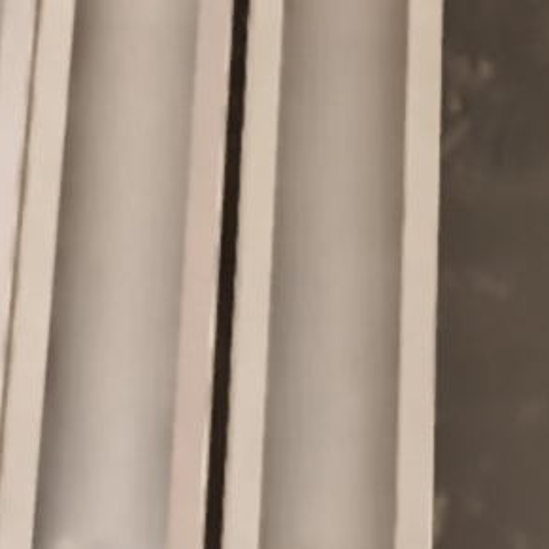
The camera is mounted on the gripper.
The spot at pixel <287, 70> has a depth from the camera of 6.2 inches.
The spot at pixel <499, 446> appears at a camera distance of 8.5 inches.
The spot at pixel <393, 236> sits 6.1 inches from the camera.
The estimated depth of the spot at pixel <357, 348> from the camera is 5.9 inches.
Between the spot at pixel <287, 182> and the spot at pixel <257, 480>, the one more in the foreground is the spot at pixel <257, 480>.
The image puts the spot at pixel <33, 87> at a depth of 5.8 inches.
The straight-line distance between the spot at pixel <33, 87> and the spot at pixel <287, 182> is 1.2 inches.
